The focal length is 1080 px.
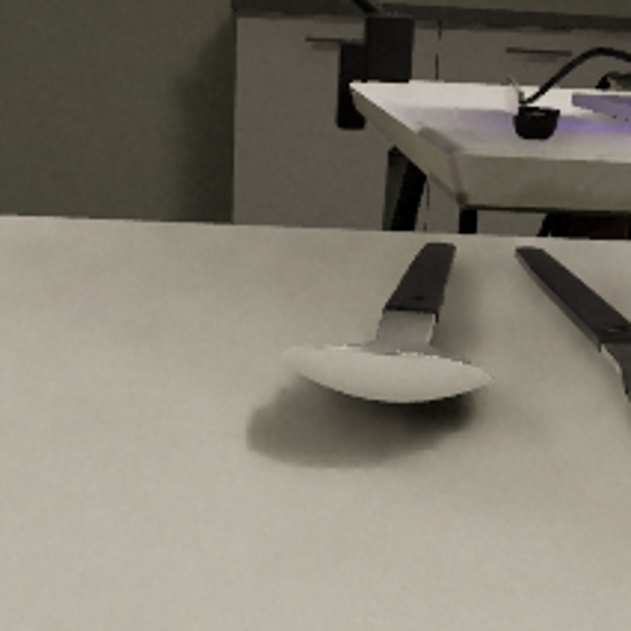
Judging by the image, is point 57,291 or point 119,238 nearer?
point 57,291

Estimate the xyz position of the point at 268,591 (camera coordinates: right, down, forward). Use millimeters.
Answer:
(-6, 36, 140)

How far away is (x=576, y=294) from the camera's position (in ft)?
0.962

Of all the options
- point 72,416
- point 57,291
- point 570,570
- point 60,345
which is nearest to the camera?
point 570,570

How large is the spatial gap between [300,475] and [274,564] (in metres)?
0.031

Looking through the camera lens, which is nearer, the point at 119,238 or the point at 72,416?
the point at 72,416

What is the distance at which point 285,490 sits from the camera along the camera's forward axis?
0.171m

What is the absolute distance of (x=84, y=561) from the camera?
146 millimetres

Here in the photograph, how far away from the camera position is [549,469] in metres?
0.183

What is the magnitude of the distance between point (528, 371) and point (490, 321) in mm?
43

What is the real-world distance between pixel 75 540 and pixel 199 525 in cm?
1.8

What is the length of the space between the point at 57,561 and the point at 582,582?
0.071 m

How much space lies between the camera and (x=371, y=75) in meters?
1.118

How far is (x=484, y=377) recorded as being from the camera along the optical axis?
0.196m

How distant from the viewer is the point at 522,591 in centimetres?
14.2

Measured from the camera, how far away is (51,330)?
0.253 metres

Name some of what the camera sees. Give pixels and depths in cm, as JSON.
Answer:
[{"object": "spoon", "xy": [422, 288], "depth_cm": 27.6}]

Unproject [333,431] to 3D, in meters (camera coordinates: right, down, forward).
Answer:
(0.003, 0.021, 0.197)
